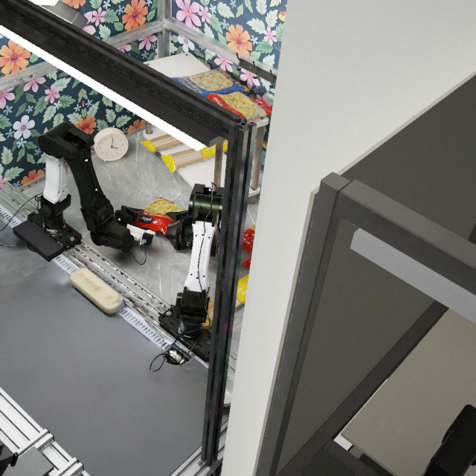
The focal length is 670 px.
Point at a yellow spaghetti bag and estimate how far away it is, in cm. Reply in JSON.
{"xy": [158, 142], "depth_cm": 242.8}
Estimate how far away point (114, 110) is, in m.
2.59
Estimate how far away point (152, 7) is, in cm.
245.5
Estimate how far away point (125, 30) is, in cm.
241.3
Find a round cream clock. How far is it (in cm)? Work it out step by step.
Pixel: (110, 138)
Edges: (94, 150), (127, 139)
Size in the image = √((127 - 94)² + (150 - 139)²) = 35 px
Actual size ≈ 12.4 cm
Depth = focal length · actual size / size in the image = 670 · 12.4 / 35 = 237.4 cm
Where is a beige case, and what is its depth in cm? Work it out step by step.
Pixel: (82, 280)
Edges: (89, 298), (103, 281)
Size in the image = √((103 - 89)² + (298 - 281)²) = 22 px
Actual size ≈ 6.6 cm
Depth = focal length · actual size / size in the image = 670 · 6.6 / 22 = 201.0 cm
